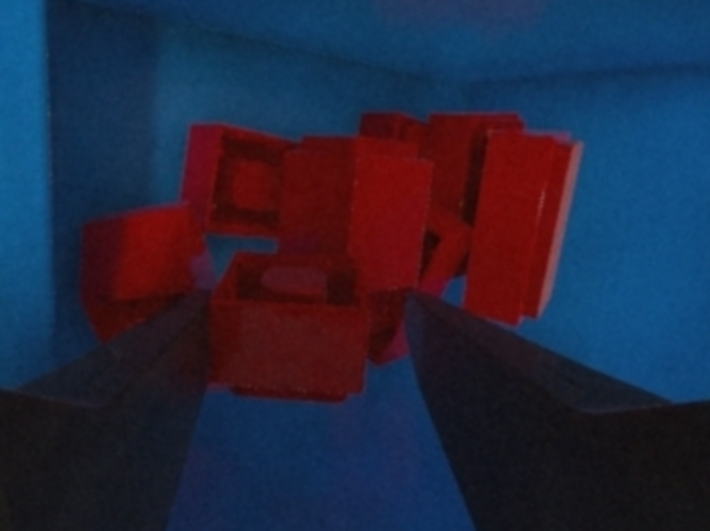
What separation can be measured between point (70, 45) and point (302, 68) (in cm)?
8.1

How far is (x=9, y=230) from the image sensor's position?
0.239 ft

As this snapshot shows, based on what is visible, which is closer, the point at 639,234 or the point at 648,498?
the point at 648,498

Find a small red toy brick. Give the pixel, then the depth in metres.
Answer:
(264, 335), 0.093 metres

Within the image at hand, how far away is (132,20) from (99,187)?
0.050m

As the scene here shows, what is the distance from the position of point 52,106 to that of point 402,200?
0.327 ft

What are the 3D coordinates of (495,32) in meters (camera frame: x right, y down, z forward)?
(0.040, -0.070, 0.143)

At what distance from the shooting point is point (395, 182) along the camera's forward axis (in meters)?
0.131

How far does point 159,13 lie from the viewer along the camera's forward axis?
4.82 inches

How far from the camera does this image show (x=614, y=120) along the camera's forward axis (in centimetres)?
20.2

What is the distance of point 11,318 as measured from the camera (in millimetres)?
77

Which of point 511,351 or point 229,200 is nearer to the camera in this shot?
point 511,351

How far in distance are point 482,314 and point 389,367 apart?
2.05 inches

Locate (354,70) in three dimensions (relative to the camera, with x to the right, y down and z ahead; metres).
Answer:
(-0.002, -0.079, 0.185)

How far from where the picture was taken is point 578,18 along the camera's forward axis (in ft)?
0.421

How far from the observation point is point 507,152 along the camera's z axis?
0.511ft

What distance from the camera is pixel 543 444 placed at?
0.221 feet

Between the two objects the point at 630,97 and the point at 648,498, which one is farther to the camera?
the point at 630,97
